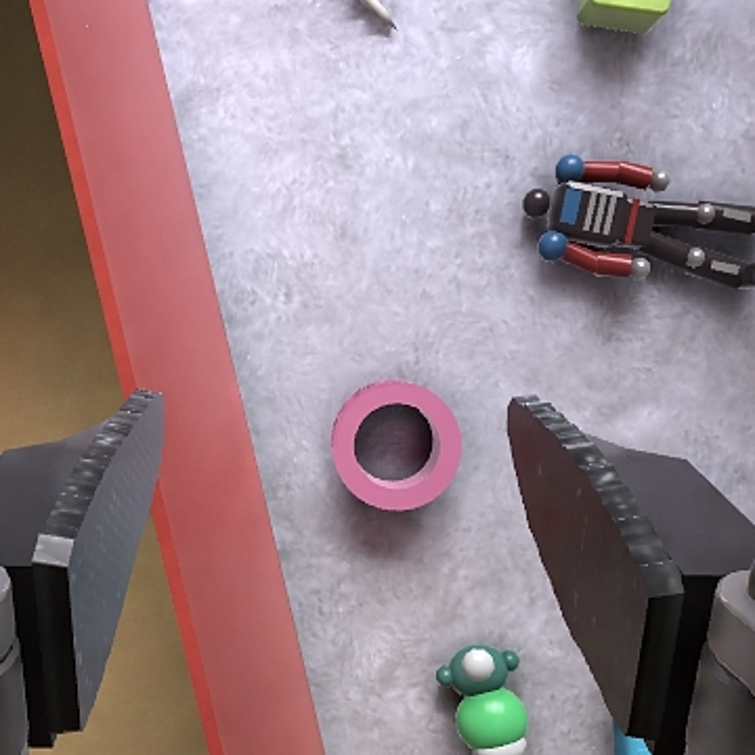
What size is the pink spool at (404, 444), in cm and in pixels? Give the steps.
True size: about 4.2 cm
Opposite edges: (331, 444), (461, 444)
Size in the image = 461 - 331 = 130 px
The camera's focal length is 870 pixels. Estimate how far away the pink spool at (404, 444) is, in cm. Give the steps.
Depth = focal length * true size / size in the image = 870 * 4.2 / 130 = 28.1 cm
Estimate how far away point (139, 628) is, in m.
0.289
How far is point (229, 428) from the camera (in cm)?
25.5
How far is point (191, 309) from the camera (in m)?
0.242
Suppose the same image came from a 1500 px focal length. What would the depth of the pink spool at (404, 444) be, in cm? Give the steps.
Depth = focal length * true size / size in the image = 1500 * 4.2 / 130 = 48.5 cm
